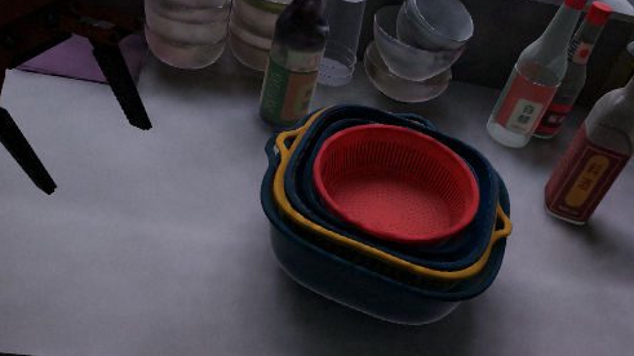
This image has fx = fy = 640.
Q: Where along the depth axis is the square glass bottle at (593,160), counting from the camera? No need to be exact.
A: 31 inches
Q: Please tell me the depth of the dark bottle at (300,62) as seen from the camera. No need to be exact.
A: 31 inches
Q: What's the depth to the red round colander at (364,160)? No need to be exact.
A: 29 inches
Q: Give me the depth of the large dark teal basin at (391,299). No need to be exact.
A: 23 inches
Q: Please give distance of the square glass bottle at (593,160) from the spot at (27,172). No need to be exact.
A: 25 inches
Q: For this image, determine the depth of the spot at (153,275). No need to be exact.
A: 25 inches
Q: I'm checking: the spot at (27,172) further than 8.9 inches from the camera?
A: yes
